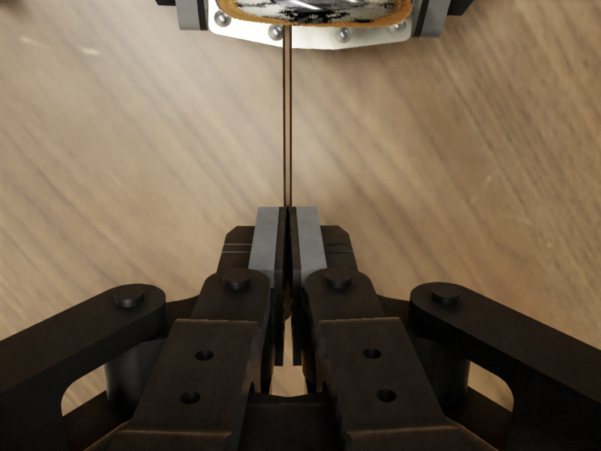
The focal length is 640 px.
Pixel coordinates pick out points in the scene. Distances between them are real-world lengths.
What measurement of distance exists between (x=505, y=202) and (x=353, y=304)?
0.12 metres

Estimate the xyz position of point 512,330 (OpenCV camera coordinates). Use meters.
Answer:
(0.034, 0.017, 0.102)

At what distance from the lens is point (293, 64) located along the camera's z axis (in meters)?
0.20

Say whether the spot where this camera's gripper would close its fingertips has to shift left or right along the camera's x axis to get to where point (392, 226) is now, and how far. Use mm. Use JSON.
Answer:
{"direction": "right", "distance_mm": 34}

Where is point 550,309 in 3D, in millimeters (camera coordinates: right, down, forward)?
(89, 30, 230)

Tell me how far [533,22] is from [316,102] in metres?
0.07

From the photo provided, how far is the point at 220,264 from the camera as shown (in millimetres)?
134

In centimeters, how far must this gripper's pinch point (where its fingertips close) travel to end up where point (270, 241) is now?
2.0

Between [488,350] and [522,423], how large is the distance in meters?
0.01

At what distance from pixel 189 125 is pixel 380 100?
0.197 ft

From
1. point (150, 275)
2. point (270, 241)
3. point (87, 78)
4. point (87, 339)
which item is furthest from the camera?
point (150, 275)

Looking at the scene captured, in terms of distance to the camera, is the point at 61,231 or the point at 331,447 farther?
the point at 61,231

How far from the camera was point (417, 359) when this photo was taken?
0.09 m

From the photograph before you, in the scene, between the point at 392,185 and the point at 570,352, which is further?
the point at 392,185

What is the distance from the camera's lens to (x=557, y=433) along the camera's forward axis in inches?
3.62

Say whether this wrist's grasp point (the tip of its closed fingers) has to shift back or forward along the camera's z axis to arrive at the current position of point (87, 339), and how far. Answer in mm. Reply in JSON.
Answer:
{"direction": "back", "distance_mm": 56}

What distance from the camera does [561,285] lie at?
0.743 feet

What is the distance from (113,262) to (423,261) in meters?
0.11

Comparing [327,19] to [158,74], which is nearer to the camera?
[327,19]

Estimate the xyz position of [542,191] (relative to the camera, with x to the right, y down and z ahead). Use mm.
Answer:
(80, -11, 213)

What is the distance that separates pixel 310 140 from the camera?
8.05 inches

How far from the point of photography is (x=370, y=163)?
0.682 feet

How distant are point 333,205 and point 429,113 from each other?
4.3cm

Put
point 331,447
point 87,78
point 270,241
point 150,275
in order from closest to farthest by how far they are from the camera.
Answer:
point 331,447, point 270,241, point 87,78, point 150,275

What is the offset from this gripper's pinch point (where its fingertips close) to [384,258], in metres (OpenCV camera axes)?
(0.032, 0.004, 0.066)

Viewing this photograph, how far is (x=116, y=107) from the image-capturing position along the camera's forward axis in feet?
0.65

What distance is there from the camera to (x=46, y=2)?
0.19 metres
